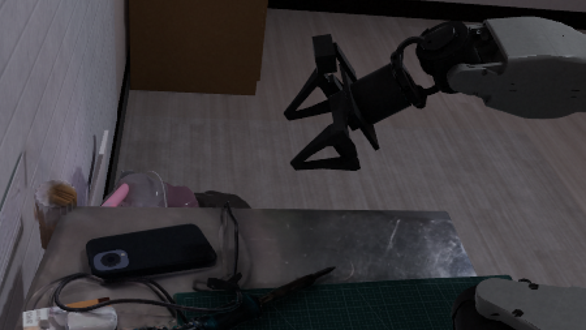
- camera range to the point at column 538, row 52: 758 mm
- the point at column 528, row 73 camera depth: 764 mm
- lens-to-black phone @ column 158, row 258 distance: 913 mm
- distance between the point at column 340, row 112 and the black phone @ column 158, row 258: 320 mm
- distance the point at column 25, row 317 to the white charger block @ column 93, row 328: 88 mm
- the white charger block @ column 93, row 328 distance to camera: 775 mm
- real distance the point at column 538, row 52 to the point at column 223, row 301: 481 mm
- the point at column 340, row 112 camera distance: 795 mm
